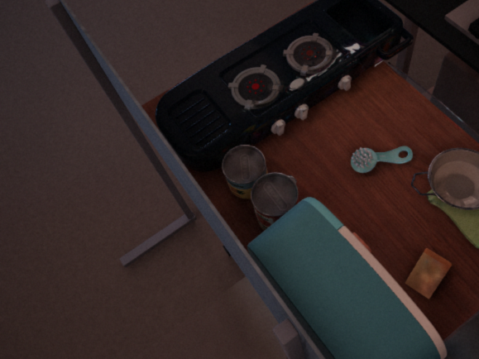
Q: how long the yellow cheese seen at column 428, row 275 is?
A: 5.9 cm
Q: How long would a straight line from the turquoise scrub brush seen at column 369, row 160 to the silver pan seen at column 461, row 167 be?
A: 13.8 cm
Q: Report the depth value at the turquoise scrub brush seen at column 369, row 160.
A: 72.4 cm
